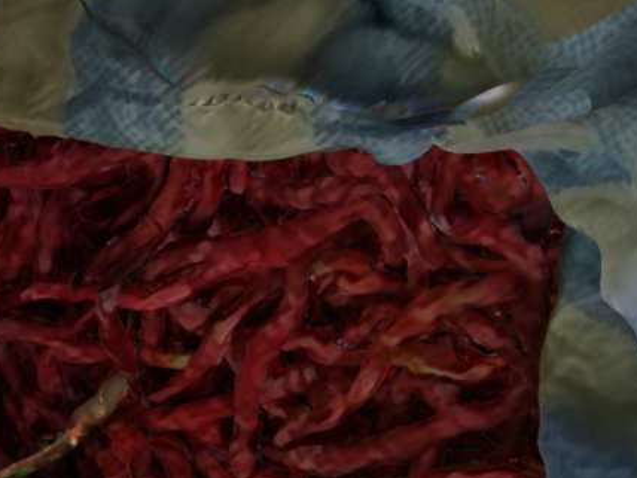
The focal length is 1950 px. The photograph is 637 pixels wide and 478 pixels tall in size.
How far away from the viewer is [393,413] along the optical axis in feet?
2.63

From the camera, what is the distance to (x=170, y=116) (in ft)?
2.38

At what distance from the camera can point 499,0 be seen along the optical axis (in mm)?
739

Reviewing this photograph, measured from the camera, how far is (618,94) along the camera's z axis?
27.21 inches

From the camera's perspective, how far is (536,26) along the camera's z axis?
73.3cm

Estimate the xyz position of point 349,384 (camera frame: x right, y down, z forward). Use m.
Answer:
(0.012, 0.060, 0.799)

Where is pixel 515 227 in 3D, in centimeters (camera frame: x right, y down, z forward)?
(7.9, -0.5, 79.5)

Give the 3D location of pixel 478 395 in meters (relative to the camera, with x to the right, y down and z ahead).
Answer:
(0.065, 0.064, 0.800)

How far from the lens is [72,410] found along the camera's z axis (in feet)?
2.64

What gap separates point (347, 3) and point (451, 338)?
14.4 cm

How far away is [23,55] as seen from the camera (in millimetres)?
754

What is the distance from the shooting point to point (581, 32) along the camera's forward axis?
2.390ft

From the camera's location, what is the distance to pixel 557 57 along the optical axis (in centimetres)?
72.9
